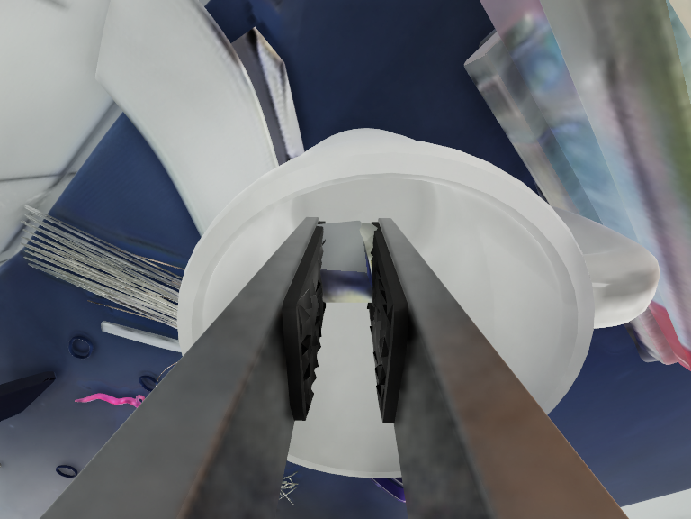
hey which is further back, the white strip @ 108,326 or the pink wavy strand @ 118,402
the pink wavy strand
hey which is further back, pixel 664,125 or pixel 26,405
pixel 26,405
hey which is further back, pixel 117,50 or pixel 357,292
pixel 117,50
hey which is further back, pixel 139,30 or pixel 210,250
pixel 139,30
What distance is pixel 533,108 from the camera at, in centimetres?
10.0 centimetres
I'm wondering how far the white strip @ 108,326 is from pixel 210,250. [centimetres]
21.3 centimetres
What's the distance between the pink wavy strand @ 118,402 and pixel 533,108, in centimetres?
35.0 centimetres
Length of the straight line joining pixel 664,125 and pixel 139,30, in centimetres?
18.0 centimetres
